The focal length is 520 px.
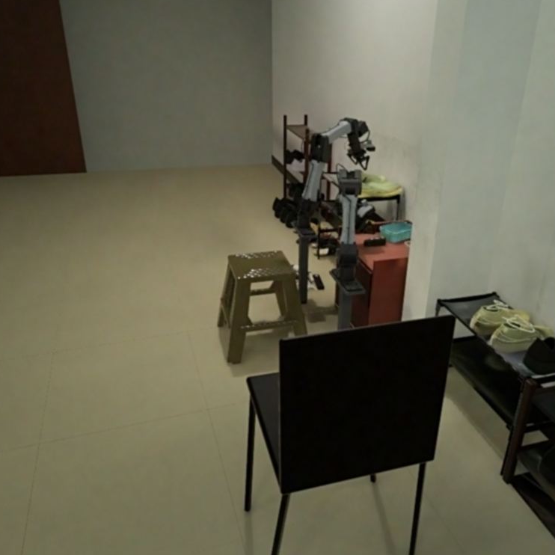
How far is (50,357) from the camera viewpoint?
7.898 ft

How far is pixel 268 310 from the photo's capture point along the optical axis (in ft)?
9.098

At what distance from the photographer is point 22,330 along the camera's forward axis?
8.584 feet

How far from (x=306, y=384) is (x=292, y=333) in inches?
60.15

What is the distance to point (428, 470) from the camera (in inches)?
69.30

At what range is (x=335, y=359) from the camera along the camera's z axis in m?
1.029

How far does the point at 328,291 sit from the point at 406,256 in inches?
30.62

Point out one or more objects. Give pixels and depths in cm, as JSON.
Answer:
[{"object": "olive-brown stool", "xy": [259, 264], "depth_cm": 235.7}, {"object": "black chair", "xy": [302, 412], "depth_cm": 106.6}]

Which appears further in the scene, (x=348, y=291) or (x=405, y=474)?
(x=348, y=291)

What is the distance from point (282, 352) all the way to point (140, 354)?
156.6 centimetres

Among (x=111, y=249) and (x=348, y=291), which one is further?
(x=111, y=249)

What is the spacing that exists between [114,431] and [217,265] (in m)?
1.487

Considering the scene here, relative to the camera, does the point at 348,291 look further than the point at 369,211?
No

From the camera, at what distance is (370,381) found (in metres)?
1.076

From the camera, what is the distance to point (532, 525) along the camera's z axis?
1556 mm

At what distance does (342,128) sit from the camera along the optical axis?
2.570 metres

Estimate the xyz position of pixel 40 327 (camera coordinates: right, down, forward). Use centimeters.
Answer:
(-115.0, 24.5, 263.3)

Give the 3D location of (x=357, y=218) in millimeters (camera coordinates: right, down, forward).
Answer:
(370, -275, 2392)
